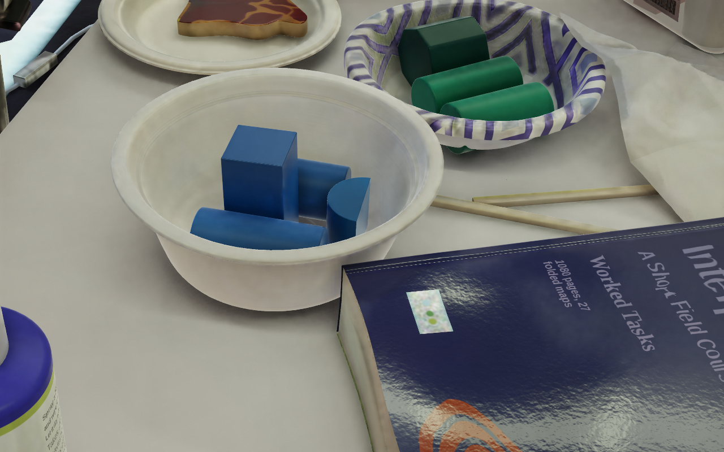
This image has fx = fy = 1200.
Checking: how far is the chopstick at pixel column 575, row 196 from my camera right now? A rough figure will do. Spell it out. Twenty-five inches.
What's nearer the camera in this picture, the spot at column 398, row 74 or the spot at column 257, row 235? The spot at column 257, row 235.
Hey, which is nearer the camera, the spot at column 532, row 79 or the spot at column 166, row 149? The spot at column 166, row 149.
